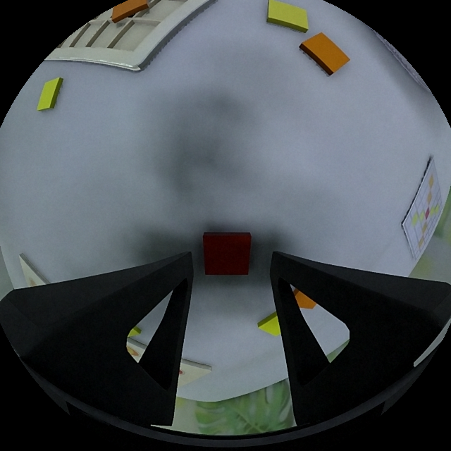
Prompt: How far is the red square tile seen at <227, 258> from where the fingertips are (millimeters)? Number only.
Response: 9

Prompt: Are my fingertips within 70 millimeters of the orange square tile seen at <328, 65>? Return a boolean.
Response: False

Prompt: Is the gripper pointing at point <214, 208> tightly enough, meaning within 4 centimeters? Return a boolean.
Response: True

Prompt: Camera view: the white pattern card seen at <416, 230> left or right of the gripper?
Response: right

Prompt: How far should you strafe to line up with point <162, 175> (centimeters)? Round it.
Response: left by 4

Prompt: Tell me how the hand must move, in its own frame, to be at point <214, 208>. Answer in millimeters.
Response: left by 9 / up by 25 / forward by 14

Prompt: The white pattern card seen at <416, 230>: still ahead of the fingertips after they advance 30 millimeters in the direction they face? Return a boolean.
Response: False

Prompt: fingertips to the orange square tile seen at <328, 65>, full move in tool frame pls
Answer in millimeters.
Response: right by 56 / up by 115 / forward by 8

